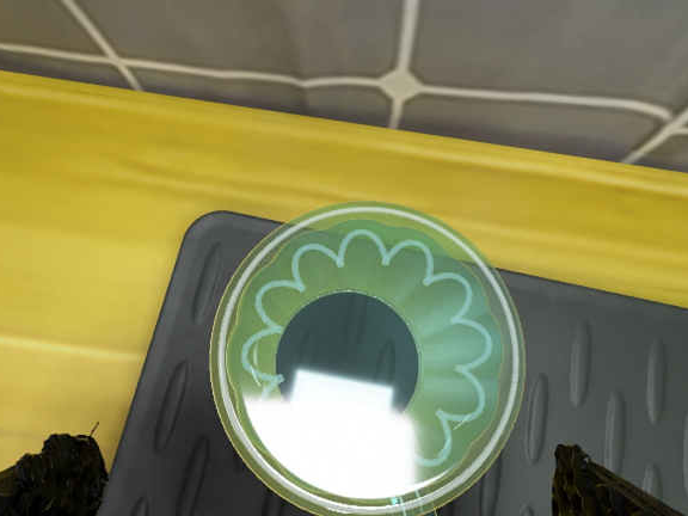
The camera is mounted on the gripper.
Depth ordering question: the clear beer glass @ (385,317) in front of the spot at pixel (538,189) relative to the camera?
yep
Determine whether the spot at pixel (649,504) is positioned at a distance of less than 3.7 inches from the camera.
yep
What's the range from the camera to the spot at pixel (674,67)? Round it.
8 inches
